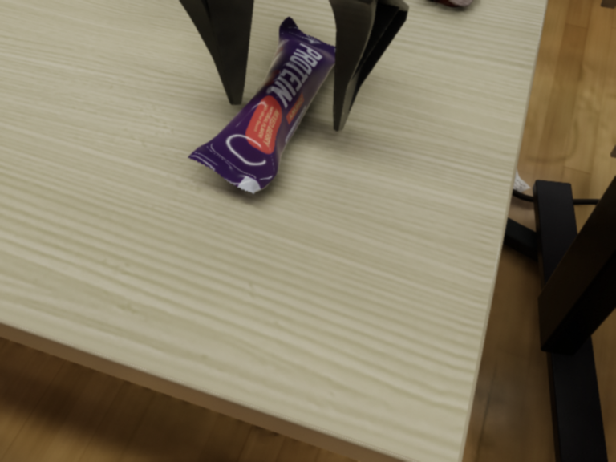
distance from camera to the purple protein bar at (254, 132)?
13 inches

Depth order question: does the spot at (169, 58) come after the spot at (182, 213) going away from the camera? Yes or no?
yes

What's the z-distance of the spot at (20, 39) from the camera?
17 inches

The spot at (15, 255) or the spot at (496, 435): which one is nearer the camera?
the spot at (15, 255)

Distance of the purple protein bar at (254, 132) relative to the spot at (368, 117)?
3 inches

